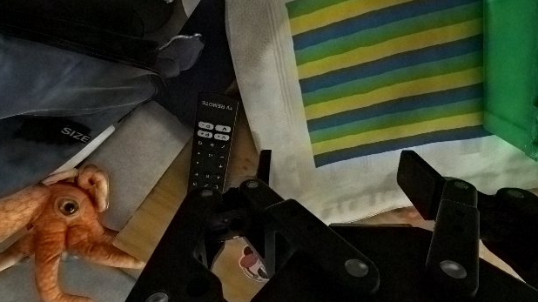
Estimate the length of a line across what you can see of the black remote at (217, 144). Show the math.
Physical span ≈ 3.7 cm
Endpoints: (192, 141), (232, 146)
Apparent span = sqrt((232 - 192)^2 + (146 - 141)^2) = 40 px
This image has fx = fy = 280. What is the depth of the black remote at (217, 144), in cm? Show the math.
Depth = focal length * physical span / apparent span = 280 * 3.7 / 40 = 25.9 cm
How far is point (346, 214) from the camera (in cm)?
29.1
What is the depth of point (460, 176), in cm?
28.0
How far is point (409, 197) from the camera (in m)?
0.150
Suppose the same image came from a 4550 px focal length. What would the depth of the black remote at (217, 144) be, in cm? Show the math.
Depth = focal length * physical span / apparent span = 4550 * 3.7 / 40 = 420.9 cm
